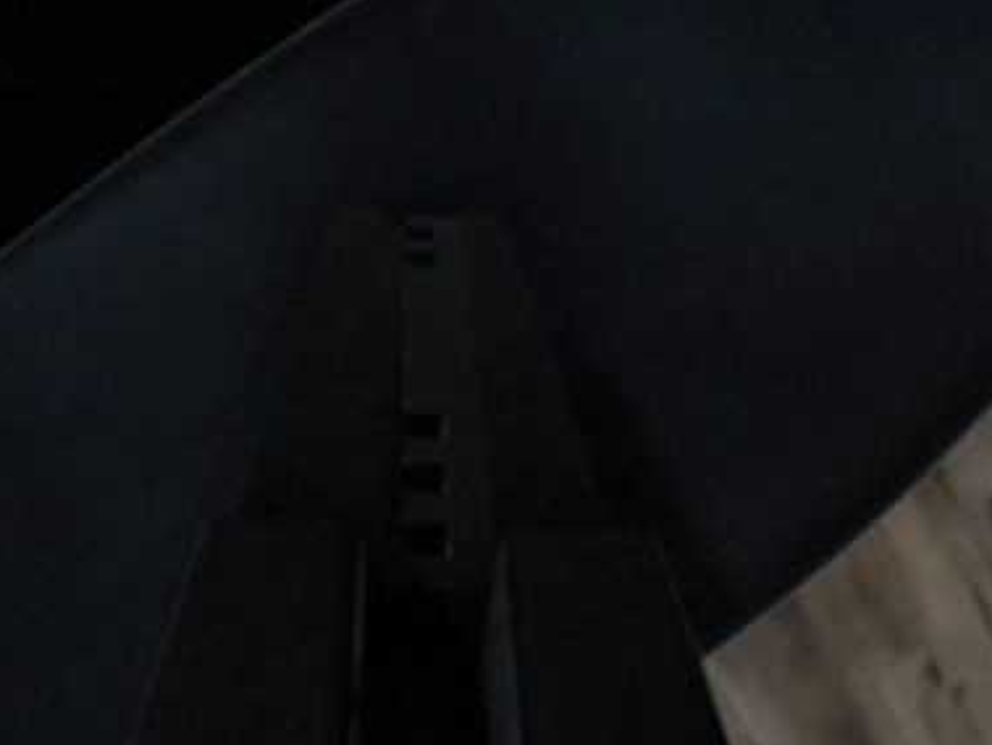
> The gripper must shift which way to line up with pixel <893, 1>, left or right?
right
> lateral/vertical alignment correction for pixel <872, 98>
2.1 inches to the right, 0.5 inches up
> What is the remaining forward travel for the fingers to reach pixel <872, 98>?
1.1 inches
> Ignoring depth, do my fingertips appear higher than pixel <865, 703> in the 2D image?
yes
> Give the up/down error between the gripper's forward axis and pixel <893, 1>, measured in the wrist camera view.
0.9 inches up
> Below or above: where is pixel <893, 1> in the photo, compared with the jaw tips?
above
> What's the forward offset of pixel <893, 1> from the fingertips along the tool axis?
1.4 inches
